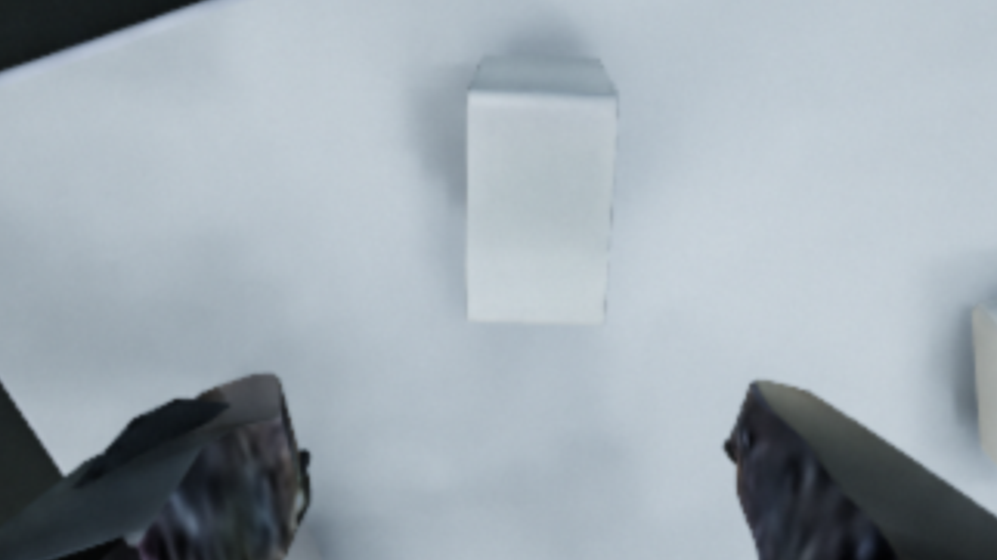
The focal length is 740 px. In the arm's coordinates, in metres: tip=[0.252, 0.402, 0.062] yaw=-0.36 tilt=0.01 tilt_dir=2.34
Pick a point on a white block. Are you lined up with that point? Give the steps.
White block: at (565, 199)
Where the gripper would land: (521, 310)
Gap right in the picture ≈ 0.006 m
Gap up in the picture ≈ 0.017 m
Picture right, in the arm's axes = (cos(yaw), sin(yaw)) = (cos(-0.36), sin(-0.36)) = (0.936, -0.352)
Picture up, in the arm's axes = (-sin(yaw), cos(yaw)) = (0.352, 0.936)
Move = gap right × picture right + gap up × picture up = 0.006 × (0.936, -0.352) + 0.017 × (0.352, 0.936) = (0.012, 0.014) m
Goal = tip + move = (0.252, 0.402) + (0.012, 0.014) = (0.264, 0.416) m
Length of the move = √(0.012² + 0.014²) = 0.018 m
Lined up (within 0.02 m)? 0.018 < 0.02, so yes
